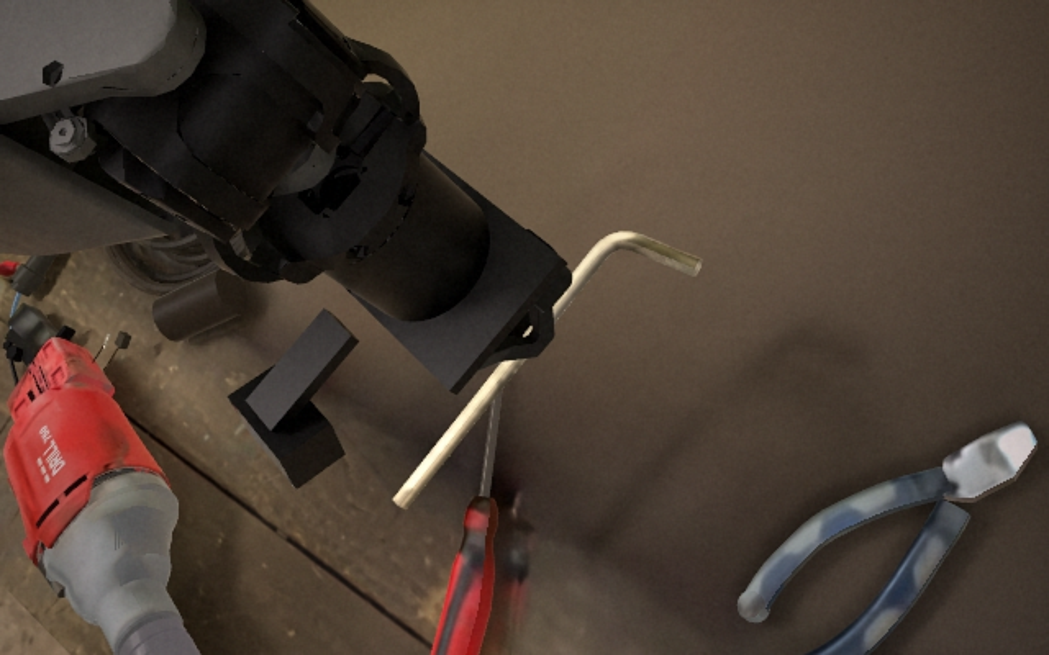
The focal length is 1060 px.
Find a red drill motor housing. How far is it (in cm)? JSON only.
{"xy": [64, 375], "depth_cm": 69.9}
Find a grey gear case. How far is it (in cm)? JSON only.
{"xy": [108, 555], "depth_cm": 61.7}
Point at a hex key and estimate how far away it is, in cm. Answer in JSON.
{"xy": [431, 469], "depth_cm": 50.4}
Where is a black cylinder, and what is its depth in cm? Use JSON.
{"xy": [190, 313], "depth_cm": 70.1}
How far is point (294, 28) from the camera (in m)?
0.29
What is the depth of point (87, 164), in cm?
38.6
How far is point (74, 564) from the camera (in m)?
0.62
